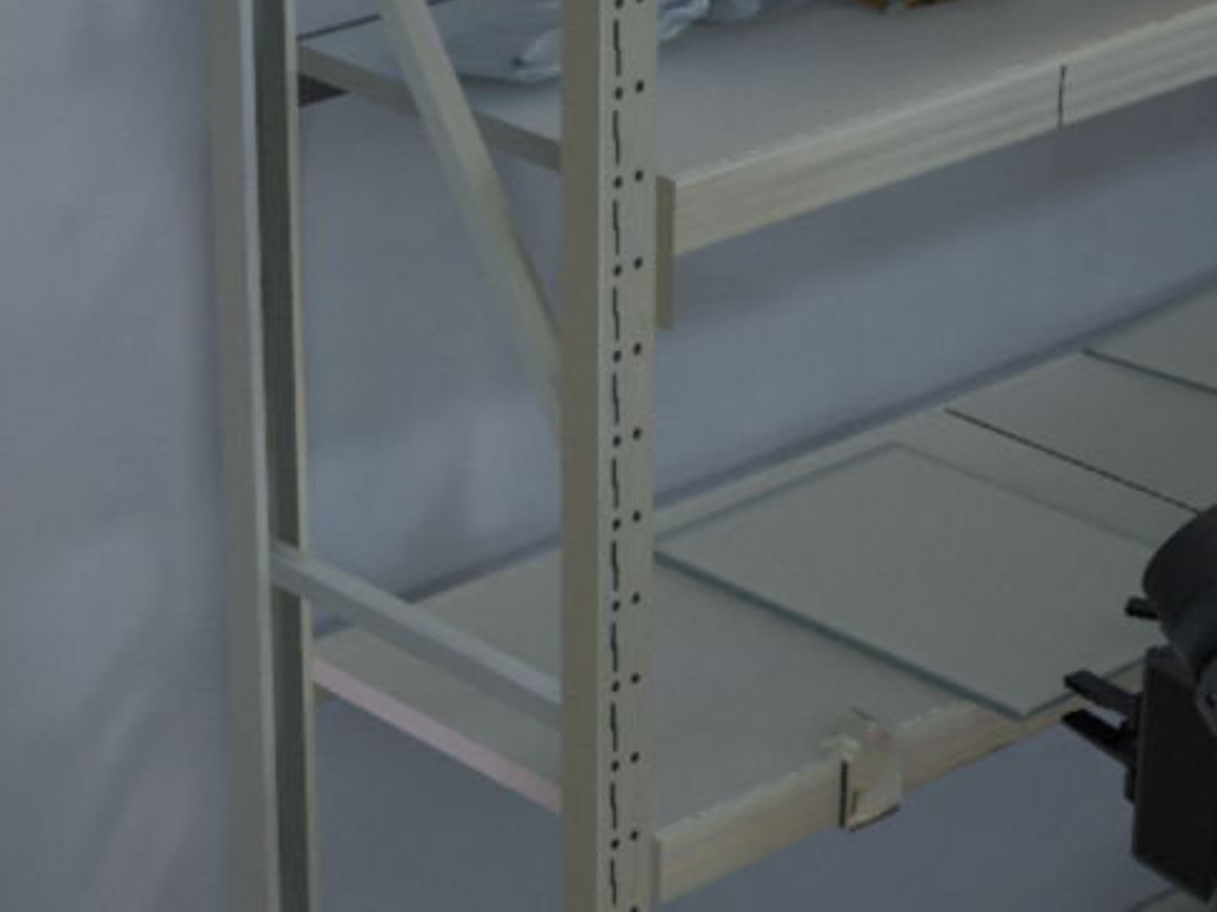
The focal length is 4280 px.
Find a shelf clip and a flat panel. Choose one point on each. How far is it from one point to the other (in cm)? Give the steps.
Shelf clip: at (880, 770), depth ≈ 305.2 cm
Flat panel: at (912, 585), depth ≈ 327.7 cm
Difference across the image ≈ 13.3 cm
Depth difference = 327.7 - 305.2 = 22.5 cm
Total distance = √(difference across the image² + depth difference²) = √(13.3² + 22.5²) = 26.1 cm
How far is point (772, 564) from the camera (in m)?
3.31
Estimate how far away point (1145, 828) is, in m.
3.04
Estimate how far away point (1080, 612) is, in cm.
323.1
